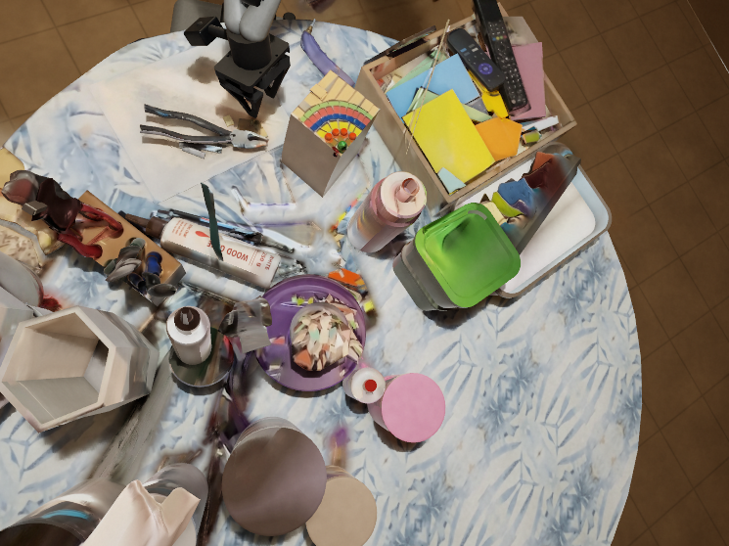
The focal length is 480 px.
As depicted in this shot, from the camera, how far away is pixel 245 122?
860mm

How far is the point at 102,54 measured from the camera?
1600 millimetres

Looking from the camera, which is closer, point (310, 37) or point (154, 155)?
point (154, 155)

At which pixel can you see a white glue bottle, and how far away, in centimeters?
(260, 266), 76.7 centimeters

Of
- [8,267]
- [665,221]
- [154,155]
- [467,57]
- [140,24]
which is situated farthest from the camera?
[665,221]

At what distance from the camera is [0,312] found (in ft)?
1.648

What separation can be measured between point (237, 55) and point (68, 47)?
129.0 centimetres

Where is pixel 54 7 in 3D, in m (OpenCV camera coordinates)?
(-1.030, -0.882, 1.592)

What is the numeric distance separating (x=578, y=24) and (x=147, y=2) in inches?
68.83

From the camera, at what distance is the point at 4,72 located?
1.518 metres

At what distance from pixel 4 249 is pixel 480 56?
2.825ft

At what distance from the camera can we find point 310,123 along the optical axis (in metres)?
0.722

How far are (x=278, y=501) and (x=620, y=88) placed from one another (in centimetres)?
221.3

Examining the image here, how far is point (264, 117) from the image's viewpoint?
87.6 centimetres

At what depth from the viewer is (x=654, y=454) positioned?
1793 mm

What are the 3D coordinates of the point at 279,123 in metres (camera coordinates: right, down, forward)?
(-0.157, -0.274, 0.880)

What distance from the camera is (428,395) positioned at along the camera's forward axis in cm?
72.8

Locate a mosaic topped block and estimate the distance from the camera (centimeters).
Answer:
(313, 153), 76.5 centimeters

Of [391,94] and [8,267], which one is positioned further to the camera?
[391,94]
